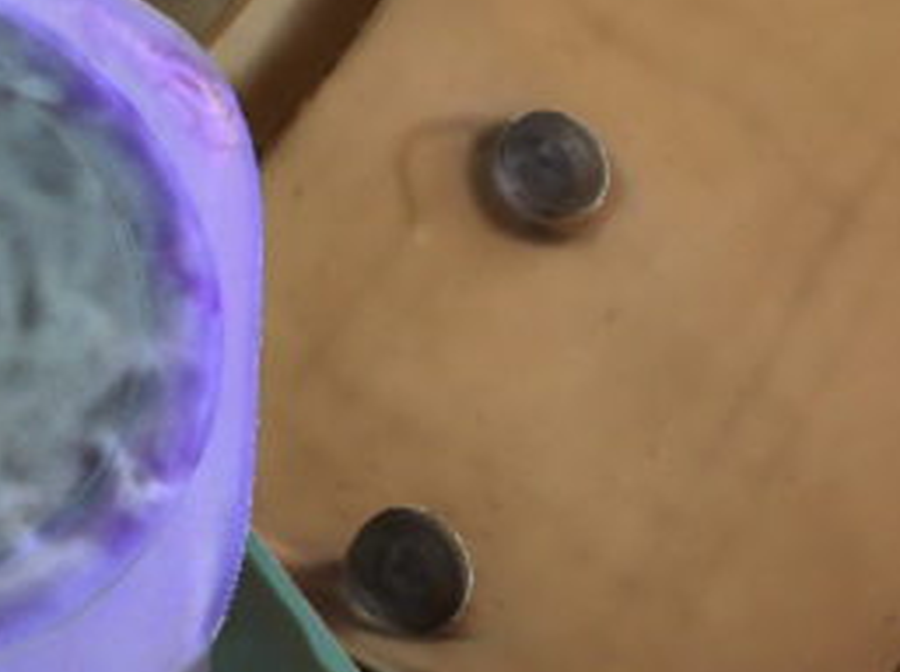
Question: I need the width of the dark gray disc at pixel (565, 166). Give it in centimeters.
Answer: 4.4cm.

